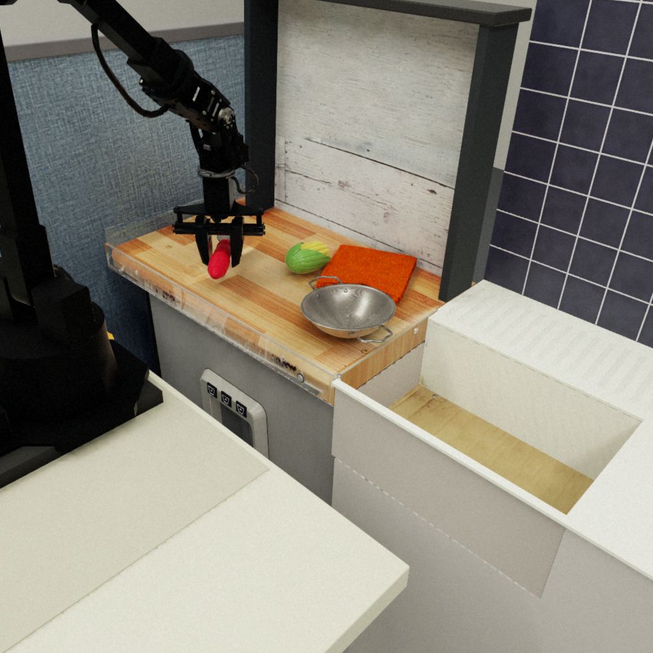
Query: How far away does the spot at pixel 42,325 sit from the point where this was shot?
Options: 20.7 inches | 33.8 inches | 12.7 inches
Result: 20.7 inches
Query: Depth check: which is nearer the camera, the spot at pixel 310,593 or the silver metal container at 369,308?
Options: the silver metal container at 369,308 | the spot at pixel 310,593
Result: the spot at pixel 310,593
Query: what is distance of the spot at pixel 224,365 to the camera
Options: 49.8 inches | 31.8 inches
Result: 31.8 inches
